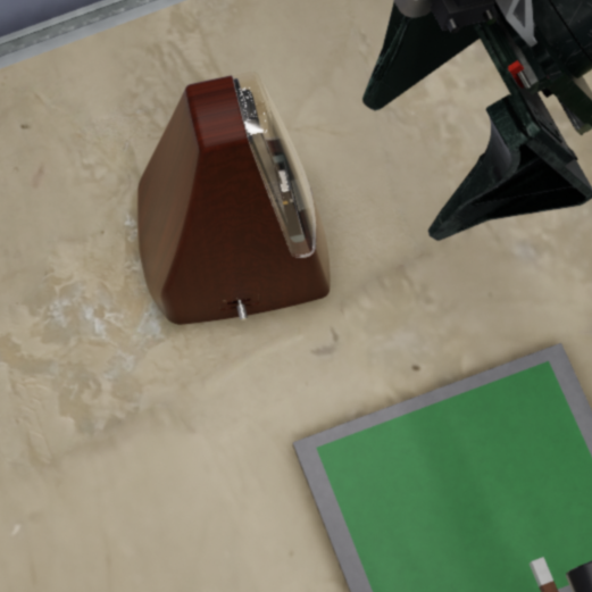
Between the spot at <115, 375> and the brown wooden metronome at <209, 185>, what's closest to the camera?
the brown wooden metronome at <209, 185>
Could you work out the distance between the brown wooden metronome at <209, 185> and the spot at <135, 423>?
0.192m
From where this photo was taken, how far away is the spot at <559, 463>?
0.873m
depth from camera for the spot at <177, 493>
0.876m
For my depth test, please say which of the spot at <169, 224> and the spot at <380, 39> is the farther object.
the spot at <380, 39>
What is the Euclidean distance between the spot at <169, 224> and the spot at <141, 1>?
0.243m
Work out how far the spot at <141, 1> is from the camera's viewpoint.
1.006m
